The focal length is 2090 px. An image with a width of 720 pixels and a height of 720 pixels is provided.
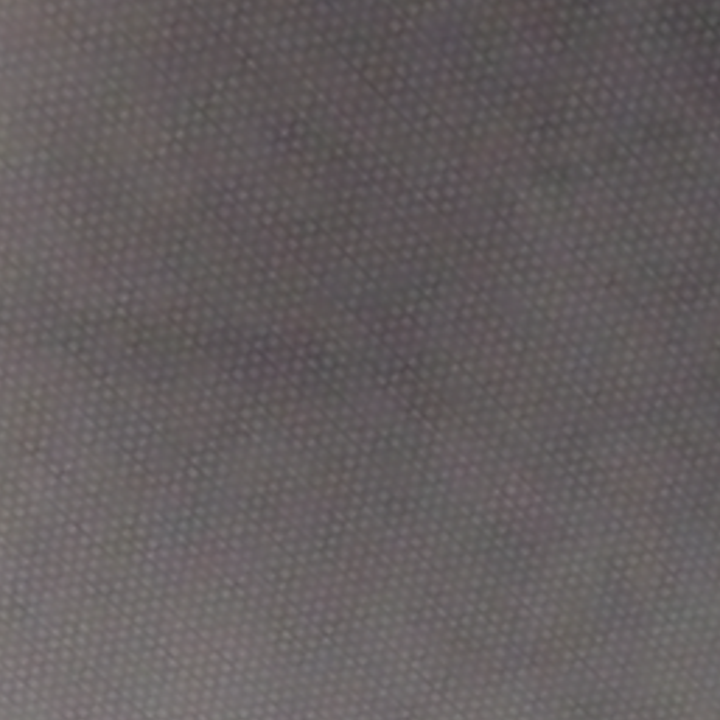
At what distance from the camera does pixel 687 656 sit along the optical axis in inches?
7.39

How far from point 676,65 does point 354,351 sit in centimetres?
3.7

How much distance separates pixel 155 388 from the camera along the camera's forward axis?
0.184m

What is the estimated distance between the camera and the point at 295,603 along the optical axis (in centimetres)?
18.9

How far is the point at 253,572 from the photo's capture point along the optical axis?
0.189 m

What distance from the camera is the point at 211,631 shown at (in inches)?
7.51

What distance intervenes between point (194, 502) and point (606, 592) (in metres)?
0.038

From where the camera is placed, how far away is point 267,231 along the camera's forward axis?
0.589 ft

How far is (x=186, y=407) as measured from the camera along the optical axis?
185 mm

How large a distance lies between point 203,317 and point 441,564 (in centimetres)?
3.1

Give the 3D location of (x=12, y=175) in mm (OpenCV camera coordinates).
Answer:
(-29, -15, 180)

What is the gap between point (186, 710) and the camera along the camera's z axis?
0.634 feet

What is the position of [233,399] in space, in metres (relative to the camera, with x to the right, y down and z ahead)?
(-0.011, 0.003, 0.184)

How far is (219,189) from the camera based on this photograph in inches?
7.04

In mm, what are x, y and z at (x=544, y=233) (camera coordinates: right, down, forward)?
(16, -11, 177)
